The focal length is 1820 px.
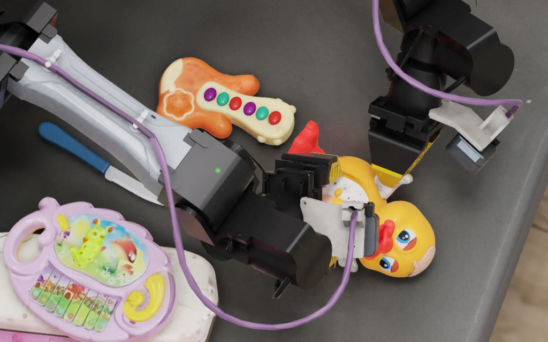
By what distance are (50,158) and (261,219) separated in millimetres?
419

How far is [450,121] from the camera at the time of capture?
1871 mm

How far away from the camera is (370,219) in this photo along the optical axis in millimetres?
1816

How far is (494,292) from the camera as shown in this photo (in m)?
1.979

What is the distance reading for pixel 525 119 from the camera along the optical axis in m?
2.060

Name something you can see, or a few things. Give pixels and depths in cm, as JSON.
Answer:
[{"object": "lilac toy piano", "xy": [105, 256], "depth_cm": 194.0}, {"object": "blue handled knife", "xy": [91, 158], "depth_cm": 205.8}]

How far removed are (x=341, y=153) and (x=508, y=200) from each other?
194 millimetres

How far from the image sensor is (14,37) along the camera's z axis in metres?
1.771

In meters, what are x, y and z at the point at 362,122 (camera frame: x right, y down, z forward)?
(0.100, -0.056, 2.069)

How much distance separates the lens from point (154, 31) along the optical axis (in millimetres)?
2136

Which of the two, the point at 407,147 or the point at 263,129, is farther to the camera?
the point at 263,129

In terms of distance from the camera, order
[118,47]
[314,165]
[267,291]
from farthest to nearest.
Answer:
[118,47] > [267,291] > [314,165]

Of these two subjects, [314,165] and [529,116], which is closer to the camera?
[314,165]

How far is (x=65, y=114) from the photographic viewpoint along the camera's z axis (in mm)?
1725

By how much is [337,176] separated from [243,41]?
29.3cm

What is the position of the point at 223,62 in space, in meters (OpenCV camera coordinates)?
(-0.058, -0.126, 2.113)

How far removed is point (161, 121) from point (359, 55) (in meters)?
0.449

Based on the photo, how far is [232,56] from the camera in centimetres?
211.6
